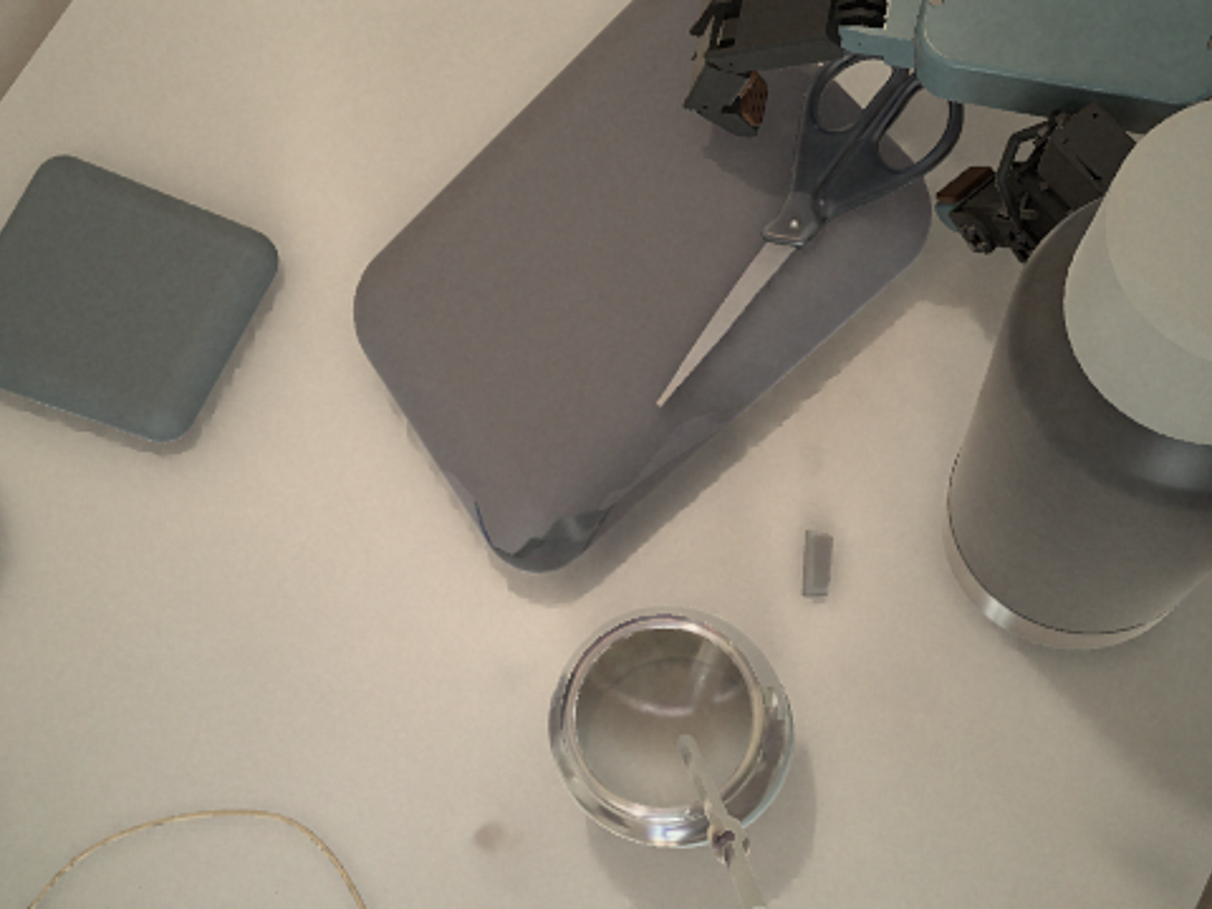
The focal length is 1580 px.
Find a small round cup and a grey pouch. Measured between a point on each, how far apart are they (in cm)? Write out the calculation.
Small round cup: pixel (652, 688), depth ≈ 54.2 cm
Grey pouch: pixel (544, 438), depth ≈ 58.0 cm
Gap in the image plane ≈ 9.4 cm
Depth gap = 58.0 − 54.2 = 3.8 cm
Distance = √(gap in the image plane² + depth gap²) = √(9.4² + 3.8²) = 10.1 cm
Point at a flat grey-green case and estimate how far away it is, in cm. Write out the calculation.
Pixel: (132, 319)
Opposite edges: (65, 411), (154, 189)
Span in pixels = √((154 − 65)² + (411 − 189)²) = 239 px
True span ≈ 10.2 cm
Depth = focal length × true span ÷ span in pixels = 1580 × 10.2 ÷ 239 = 67.4 cm
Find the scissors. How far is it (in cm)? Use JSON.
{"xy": [831, 165], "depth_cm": 58.9}
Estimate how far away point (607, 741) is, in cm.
53.8
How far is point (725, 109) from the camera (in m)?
0.578
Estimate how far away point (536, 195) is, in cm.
61.0
